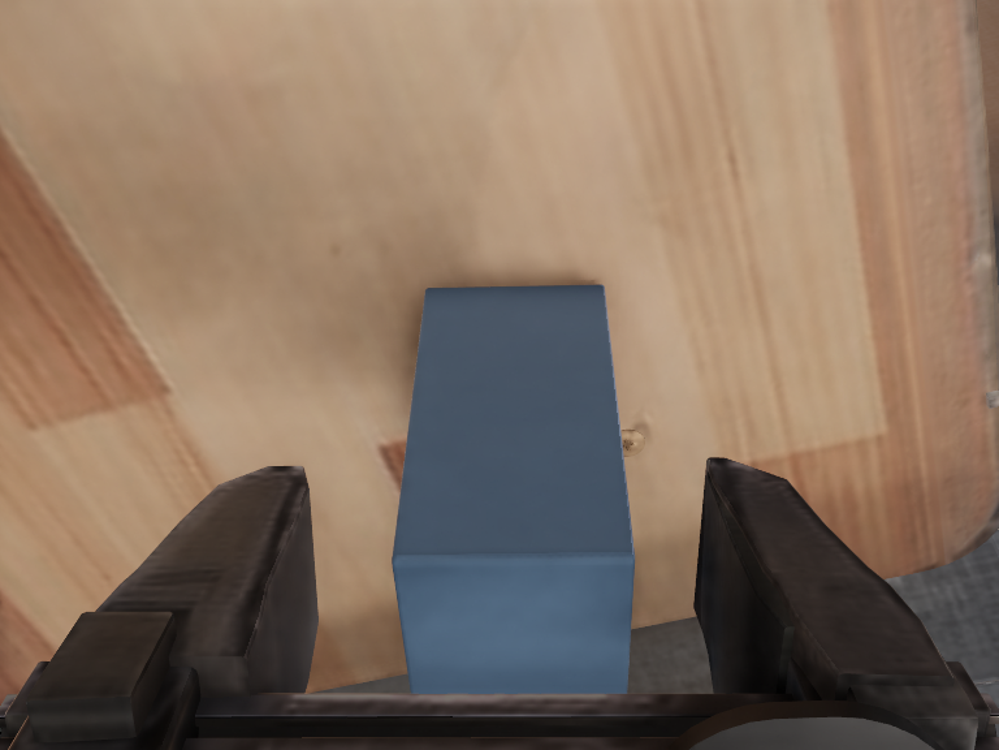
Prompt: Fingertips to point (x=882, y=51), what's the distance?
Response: 0.087 m

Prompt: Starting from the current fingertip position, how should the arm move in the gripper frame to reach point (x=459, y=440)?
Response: 0.007 m left, then 0.010 m up, then 0.007 m forward

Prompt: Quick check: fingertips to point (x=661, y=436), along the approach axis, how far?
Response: 0.053 m

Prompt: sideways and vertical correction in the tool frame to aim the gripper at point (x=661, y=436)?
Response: 0.029 m right, then 0.012 m down

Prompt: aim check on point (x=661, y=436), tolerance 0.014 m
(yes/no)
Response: No

